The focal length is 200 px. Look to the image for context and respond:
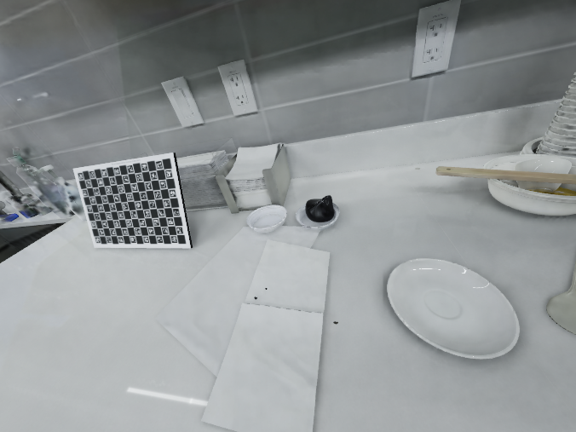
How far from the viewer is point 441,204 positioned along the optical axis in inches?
15.32

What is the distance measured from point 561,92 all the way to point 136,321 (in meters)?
0.949

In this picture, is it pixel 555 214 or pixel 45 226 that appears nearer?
pixel 555 214

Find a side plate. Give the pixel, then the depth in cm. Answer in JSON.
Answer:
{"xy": [466, 313], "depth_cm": 23.0}

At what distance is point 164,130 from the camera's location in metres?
0.609

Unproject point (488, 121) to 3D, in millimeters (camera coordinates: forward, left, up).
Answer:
(454, -469, 222)

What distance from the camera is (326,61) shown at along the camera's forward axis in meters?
0.447

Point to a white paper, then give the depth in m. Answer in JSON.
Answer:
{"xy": [270, 326], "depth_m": 0.265}

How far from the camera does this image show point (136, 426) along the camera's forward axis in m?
0.221

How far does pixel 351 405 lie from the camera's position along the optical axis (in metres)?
0.198

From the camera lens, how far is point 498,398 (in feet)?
0.593

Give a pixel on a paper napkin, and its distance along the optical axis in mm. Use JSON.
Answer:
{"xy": [207, 329], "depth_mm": 287}

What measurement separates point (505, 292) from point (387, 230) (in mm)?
163

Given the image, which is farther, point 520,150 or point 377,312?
point 520,150

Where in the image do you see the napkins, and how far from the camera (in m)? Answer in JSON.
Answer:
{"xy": [257, 161], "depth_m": 0.526}

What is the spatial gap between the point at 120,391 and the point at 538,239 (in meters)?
0.600

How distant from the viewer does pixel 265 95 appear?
1.664ft

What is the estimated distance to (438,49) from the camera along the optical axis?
0.402m

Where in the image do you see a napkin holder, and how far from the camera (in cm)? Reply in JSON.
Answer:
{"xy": [280, 178], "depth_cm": 49.8}

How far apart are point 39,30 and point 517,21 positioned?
3.535ft

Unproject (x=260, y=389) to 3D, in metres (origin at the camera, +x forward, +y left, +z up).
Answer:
(0.218, 0.029, -0.185)

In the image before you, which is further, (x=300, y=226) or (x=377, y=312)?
(x=300, y=226)

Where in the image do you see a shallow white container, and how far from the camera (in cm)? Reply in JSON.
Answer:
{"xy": [280, 212], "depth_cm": 47.2}
